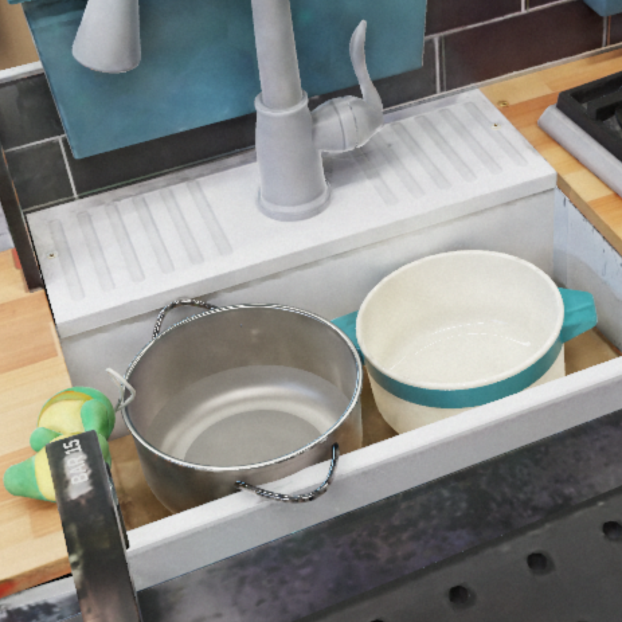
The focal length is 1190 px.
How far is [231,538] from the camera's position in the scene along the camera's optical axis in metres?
0.606

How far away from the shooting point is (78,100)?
69.7cm

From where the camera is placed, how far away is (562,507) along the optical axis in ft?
1.243

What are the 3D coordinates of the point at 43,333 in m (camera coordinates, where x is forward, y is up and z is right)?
(0.687, -0.012, -0.152)

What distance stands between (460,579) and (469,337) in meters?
0.436

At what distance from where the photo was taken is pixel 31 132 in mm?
740

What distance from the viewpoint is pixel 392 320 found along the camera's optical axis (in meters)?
0.764

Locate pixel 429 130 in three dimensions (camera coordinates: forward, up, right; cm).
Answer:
(80.4, 12.3, 8.1)

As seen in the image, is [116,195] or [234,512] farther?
[116,195]

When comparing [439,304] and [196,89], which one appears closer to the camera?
[196,89]

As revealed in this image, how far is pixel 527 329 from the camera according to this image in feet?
2.505

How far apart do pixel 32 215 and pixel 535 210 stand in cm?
32.6

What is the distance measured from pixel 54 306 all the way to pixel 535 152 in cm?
32.1

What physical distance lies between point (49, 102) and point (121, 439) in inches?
8.45

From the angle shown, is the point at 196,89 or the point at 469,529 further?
the point at 196,89

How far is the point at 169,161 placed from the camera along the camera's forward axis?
0.787 m

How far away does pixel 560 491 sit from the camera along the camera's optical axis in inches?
15.11
